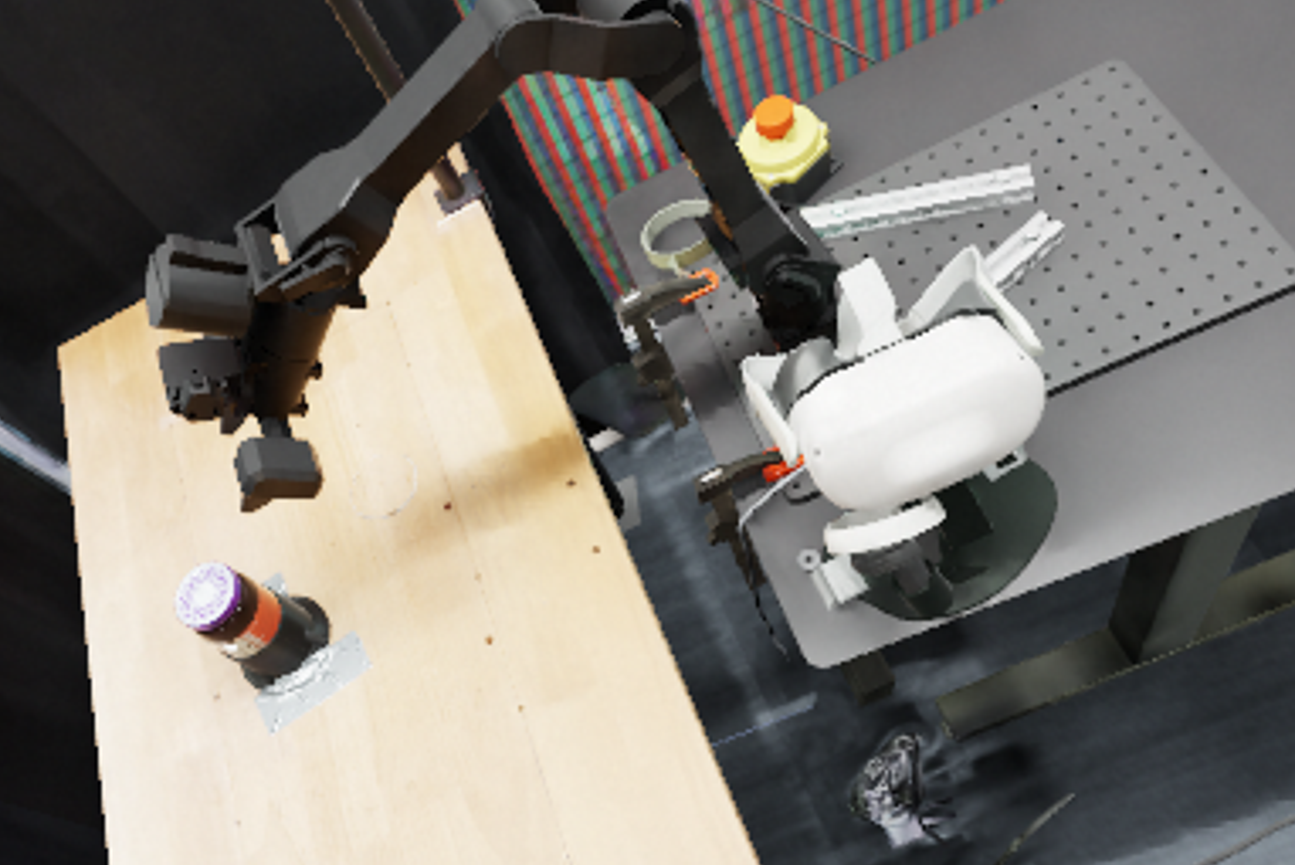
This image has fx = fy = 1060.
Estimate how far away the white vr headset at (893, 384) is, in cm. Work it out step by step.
Actual span ≈ 19.2 cm
Edges: (784, 457), (1013, 305)
Span in pixels = √((1013 − 784)² + (457 − 305)²) = 275 px
Depth = focal length × actual span ÷ span in pixels = 1060 × 19.2 ÷ 275 = 74.0 cm
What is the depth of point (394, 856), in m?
0.950
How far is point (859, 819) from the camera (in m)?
1.642
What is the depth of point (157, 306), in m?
0.732
